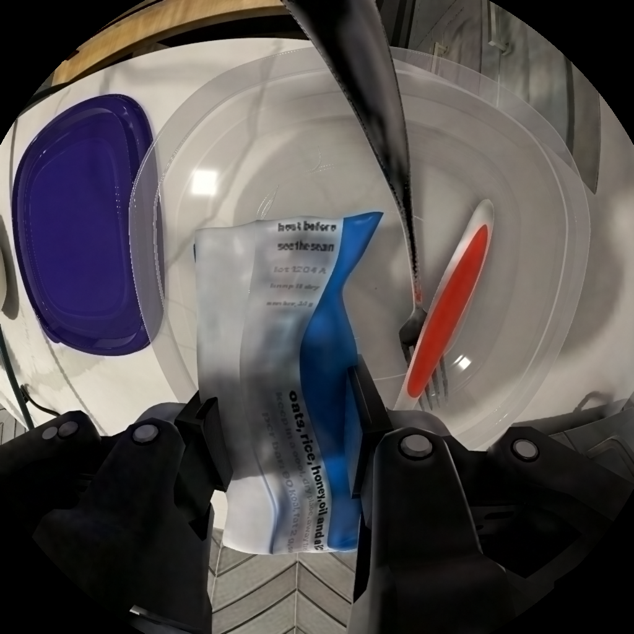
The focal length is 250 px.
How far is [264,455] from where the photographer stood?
5.3 centimetres

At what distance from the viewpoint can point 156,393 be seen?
0.154m

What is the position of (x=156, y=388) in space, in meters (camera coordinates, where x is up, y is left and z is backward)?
(-0.053, 0.119, -0.152)

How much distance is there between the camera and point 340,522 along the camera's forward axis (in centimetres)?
6.5

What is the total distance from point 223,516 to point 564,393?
497 millimetres

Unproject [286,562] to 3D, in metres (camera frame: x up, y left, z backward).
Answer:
(-0.468, 0.057, -0.306)

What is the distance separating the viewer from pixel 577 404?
0.603 feet

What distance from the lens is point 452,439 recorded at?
0.038 meters

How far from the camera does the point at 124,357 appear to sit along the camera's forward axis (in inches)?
5.51

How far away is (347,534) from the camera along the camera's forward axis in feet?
0.209

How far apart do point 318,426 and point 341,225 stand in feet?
0.164

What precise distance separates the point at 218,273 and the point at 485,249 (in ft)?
0.362

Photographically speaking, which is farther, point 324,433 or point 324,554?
point 324,554

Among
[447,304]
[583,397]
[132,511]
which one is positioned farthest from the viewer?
[583,397]

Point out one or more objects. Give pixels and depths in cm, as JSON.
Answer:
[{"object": "fork", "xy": [373, 92], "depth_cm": 4.0}, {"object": "candy bar", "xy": [279, 376], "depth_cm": 5.4}]

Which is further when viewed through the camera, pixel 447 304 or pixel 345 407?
pixel 447 304

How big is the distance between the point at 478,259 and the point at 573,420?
1.208 feet

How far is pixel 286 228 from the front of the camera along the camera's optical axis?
0.174 feet
